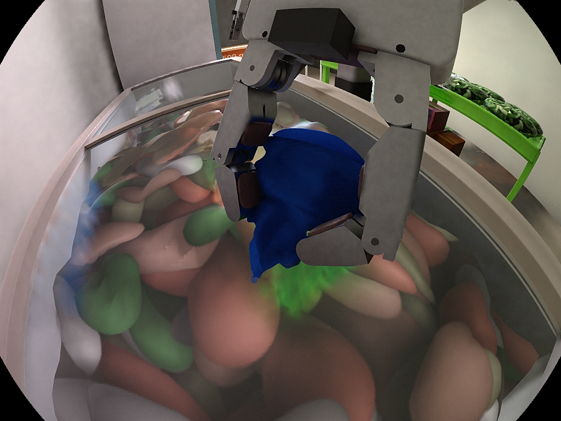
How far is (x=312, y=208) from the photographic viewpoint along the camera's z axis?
6.63 inches

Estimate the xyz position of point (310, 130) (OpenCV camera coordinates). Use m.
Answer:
(0.029, -0.078, 0.200)

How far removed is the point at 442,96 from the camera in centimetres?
100.5

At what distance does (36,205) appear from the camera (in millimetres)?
237

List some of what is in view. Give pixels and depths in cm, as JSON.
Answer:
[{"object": "sliding lid", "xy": [202, 88], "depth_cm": 61.7}, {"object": "greens", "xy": [496, 107], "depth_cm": 69.2}]

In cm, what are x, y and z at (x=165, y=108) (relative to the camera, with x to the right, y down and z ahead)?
(-31.6, -28.0, 49.7)

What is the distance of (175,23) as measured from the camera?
2.852 ft

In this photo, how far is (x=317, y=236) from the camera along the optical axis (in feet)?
0.47

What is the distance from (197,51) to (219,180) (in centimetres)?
140.4

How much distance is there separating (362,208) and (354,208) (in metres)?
0.03

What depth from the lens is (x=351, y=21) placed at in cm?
8.6

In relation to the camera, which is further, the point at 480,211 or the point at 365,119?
the point at 365,119

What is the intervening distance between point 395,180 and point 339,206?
5.7cm

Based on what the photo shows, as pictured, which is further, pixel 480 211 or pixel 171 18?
pixel 171 18

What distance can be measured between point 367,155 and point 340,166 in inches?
1.81

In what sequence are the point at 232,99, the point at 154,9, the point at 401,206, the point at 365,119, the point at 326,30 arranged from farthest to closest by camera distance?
the point at 154,9 > the point at 365,119 > the point at 232,99 > the point at 401,206 > the point at 326,30

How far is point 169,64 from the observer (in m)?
1.05

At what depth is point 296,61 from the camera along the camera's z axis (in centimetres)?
14.5
